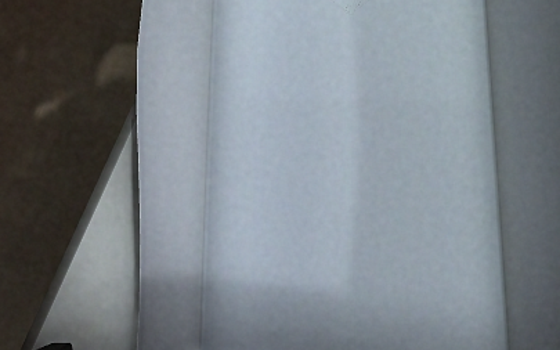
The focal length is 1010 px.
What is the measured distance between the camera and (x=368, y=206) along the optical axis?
168mm

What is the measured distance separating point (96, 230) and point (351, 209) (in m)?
0.042

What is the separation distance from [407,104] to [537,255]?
0.035 metres

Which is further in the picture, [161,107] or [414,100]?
[414,100]

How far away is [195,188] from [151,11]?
0.099ft

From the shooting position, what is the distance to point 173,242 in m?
0.151

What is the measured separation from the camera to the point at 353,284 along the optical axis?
0.539 ft

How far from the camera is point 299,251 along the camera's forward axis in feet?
0.544

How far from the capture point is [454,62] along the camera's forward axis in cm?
17.7

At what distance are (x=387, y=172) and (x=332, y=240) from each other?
0.015 meters

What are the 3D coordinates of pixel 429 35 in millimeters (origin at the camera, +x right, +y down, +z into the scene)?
(26, -25, 178)

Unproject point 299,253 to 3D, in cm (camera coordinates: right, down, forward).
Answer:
(0.3, 1.3, 16.6)

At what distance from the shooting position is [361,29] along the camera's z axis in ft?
0.585

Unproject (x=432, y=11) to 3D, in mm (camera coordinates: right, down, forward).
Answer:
(27, -29, 180)

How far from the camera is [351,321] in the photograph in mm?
163

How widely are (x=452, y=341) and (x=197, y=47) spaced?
6.3 centimetres

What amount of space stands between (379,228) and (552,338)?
3.3cm

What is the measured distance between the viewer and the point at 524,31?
0.543ft

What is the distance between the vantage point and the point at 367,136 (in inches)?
6.78
